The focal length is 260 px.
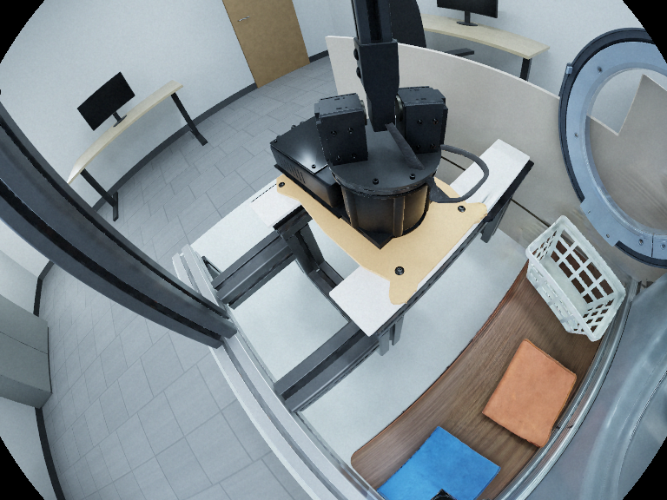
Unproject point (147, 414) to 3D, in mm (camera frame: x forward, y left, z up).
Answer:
(1070, 1107, -978)

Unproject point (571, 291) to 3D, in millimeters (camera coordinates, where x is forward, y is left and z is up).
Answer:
(262, -338, -59)

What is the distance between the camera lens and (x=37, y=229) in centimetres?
8.8

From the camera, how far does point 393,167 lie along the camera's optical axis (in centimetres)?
19.2

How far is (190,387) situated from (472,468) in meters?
1.42

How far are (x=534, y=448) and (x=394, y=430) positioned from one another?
18.0 centimetres

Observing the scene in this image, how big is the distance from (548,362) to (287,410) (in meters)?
0.31

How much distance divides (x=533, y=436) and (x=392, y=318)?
23.0 cm

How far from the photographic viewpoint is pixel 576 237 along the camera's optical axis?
0.25m

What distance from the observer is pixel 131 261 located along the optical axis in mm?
161

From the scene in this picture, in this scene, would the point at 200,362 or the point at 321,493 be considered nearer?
the point at 321,493

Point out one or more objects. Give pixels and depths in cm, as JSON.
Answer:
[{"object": "orange cloth", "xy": [525, 380], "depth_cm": 22.2}, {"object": "white plastic basket", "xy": [558, 291], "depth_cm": 21.9}]

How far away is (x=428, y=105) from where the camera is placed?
157 millimetres

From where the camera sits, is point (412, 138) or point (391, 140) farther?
point (391, 140)

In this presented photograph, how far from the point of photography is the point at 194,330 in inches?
9.61

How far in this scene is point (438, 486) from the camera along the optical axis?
0.609 ft

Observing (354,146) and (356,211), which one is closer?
(354,146)

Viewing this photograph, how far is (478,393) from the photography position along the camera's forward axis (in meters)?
0.24
